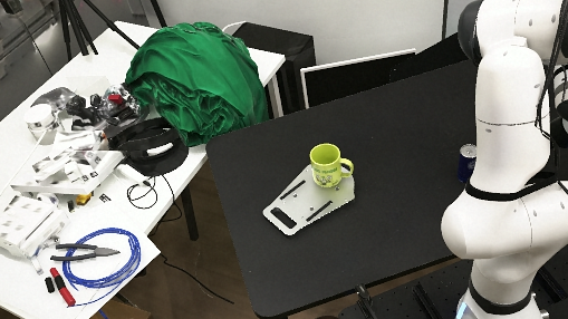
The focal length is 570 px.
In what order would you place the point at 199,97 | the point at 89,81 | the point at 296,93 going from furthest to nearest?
the point at 296,93, the point at 89,81, the point at 199,97

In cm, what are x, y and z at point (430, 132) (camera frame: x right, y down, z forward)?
(45.3, -8.5, 175.8)

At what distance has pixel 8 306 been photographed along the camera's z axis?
1.556 meters

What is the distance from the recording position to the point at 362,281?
1.433 m

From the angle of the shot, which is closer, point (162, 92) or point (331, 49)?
point (162, 92)

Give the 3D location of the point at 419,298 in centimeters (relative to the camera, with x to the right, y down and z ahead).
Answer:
(31.2, 32.1, 130.8)

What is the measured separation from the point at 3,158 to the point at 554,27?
1.801 metres

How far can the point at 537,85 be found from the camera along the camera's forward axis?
850 mm

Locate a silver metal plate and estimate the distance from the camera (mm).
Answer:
[307,205], 1599 mm

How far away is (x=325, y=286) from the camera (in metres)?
1.438

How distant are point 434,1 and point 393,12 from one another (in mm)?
197

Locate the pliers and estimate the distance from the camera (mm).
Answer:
(94, 254), 1612 mm

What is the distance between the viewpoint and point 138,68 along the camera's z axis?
77.64 inches

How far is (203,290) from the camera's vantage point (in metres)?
2.294

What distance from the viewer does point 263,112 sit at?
2137mm

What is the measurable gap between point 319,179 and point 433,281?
0.431 metres

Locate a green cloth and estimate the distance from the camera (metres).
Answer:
[190, 60], 1.909 metres

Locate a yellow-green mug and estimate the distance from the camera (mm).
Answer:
(328, 154), 1647 mm

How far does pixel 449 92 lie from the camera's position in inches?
73.66

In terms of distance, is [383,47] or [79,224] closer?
[79,224]

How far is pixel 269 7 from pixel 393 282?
1463 mm
